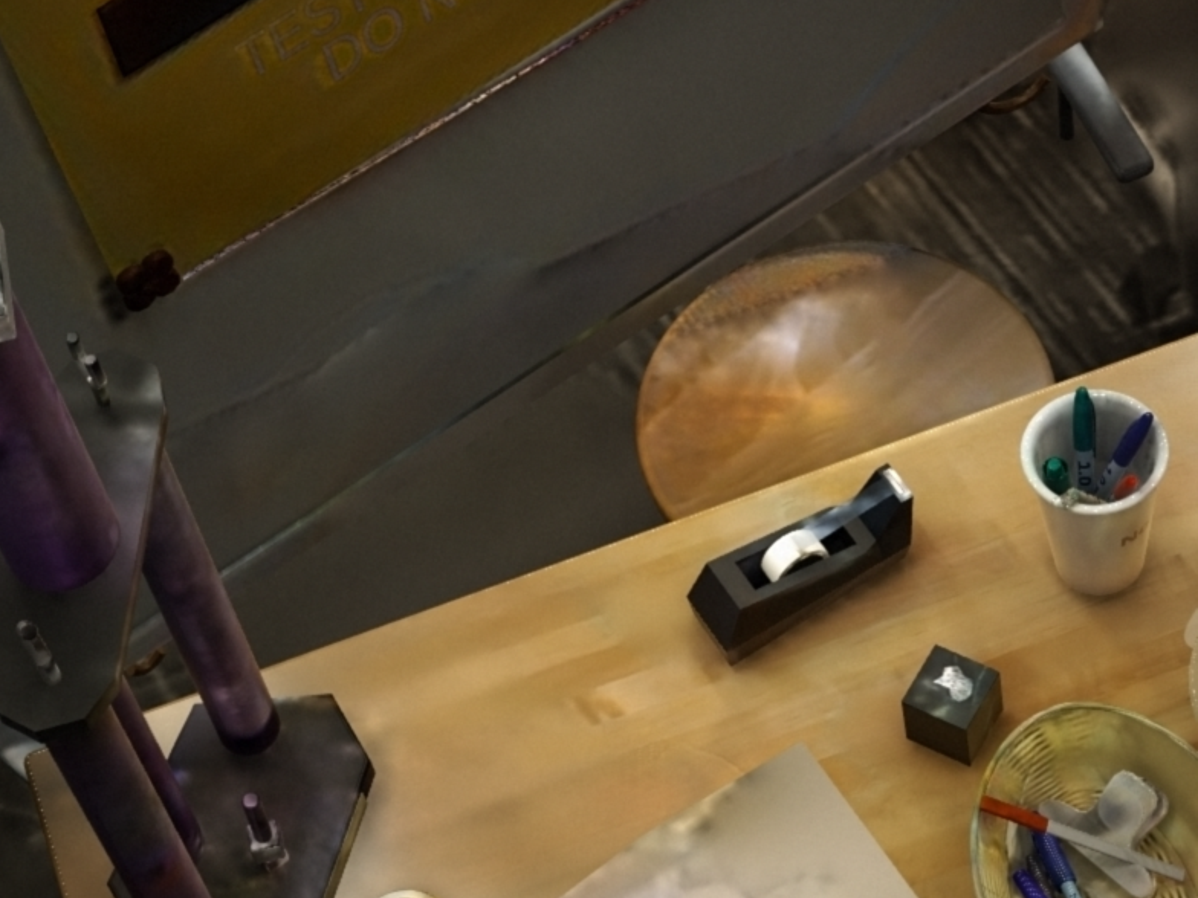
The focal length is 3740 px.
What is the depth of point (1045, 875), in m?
2.33
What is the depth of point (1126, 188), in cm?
377.5
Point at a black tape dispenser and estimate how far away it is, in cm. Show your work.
Pixel: (770, 576)
Endpoints: (701, 625), (911, 493)
Span in the image = sqrt((911 - 701)^2 + (625 - 493)^2) = 248 px
Physical span: about 16.2 cm
Depth = focal length * physical span / span in the image = 3740 * 16.2 / 248 = 244.3 cm
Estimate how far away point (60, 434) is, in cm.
195.5
